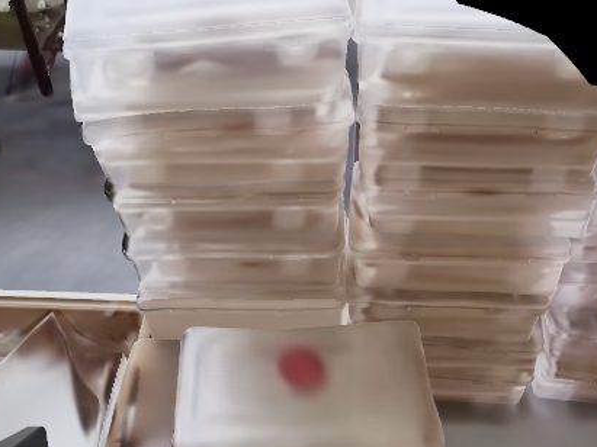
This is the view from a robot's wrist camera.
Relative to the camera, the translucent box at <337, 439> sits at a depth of 271 mm.
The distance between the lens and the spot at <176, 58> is 241 mm.
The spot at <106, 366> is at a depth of 372 mm.
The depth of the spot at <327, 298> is 334 mm.
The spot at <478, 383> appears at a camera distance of 381 mm.
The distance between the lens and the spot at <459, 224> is 301 mm.
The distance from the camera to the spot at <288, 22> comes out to 235 mm.
